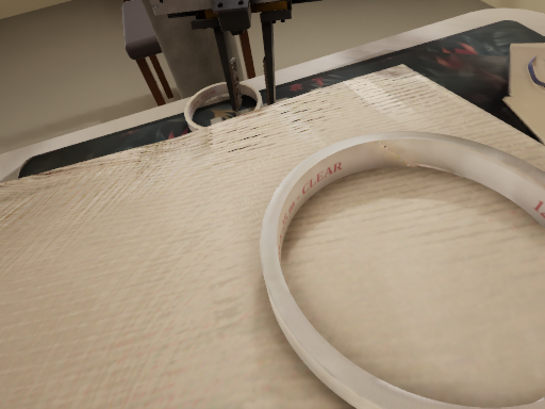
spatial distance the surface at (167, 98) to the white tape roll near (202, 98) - 58.8 inches
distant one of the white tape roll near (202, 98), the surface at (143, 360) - the white tape roll near (202, 98)
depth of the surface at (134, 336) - 3.2 inches
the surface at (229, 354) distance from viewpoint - 2.9 inches
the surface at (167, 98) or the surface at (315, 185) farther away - the surface at (167, 98)
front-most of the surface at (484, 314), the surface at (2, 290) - the surface at (484, 314)
